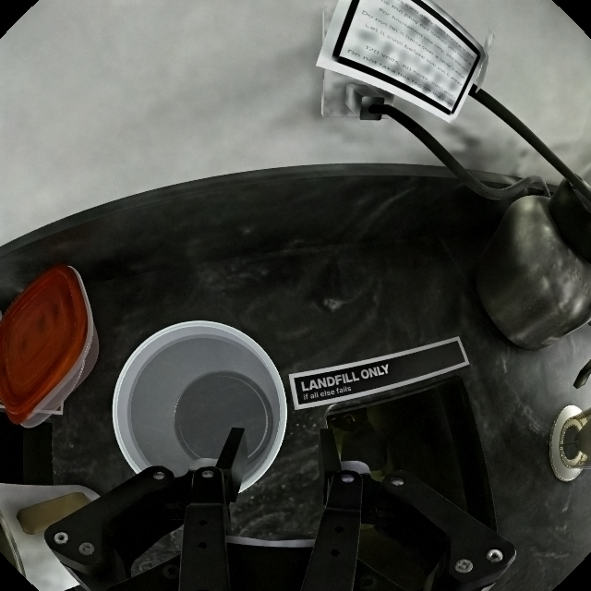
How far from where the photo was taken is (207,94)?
0.533 feet

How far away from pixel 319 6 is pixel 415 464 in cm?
73.1

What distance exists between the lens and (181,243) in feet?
0.875

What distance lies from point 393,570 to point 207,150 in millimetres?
732

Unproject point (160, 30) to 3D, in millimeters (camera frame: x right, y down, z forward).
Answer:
(-96, -187, 106)

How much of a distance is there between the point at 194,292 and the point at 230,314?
0.169 feet

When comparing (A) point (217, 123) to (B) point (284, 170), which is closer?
(A) point (217, 123)

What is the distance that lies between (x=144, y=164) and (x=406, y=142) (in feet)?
0.836

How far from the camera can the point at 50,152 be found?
0.151 metres

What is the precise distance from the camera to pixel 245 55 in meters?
0.141

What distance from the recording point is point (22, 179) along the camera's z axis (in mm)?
156

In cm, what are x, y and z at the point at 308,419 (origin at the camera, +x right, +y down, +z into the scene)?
(1.1, 10.5, 21.1)

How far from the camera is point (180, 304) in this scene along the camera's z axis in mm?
270

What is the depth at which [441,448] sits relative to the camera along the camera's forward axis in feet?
1.248

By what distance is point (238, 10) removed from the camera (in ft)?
0.354

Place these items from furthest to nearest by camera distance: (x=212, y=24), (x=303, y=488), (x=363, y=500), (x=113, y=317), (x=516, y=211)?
1. (x=113, y=317)
2. (x=516, y=211)
3. (x=303, y=488)
4. (x=212, y=24)
5. (x=363, y=500)

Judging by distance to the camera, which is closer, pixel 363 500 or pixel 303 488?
pixel 363 500
